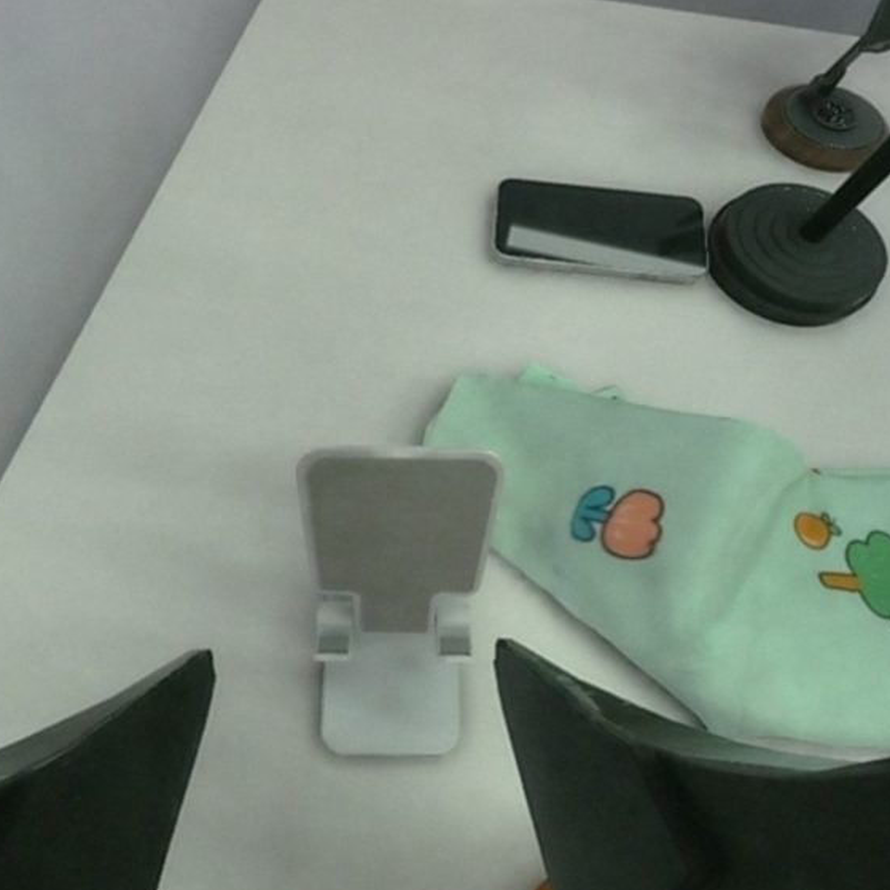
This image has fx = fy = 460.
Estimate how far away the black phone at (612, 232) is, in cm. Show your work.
Real size ≈ 14.8 cm
Edges: (492, 220), (706, 242)
Size in the image = √((706 - 492)² + (242 - 220)²) = 215 px
Distance = focal length · real size / size in the image = 460 · 14.8 / 215 = 31.7 cm
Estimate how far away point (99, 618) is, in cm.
24.4
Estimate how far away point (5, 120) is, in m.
0.257
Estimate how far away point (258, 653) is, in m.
0.239
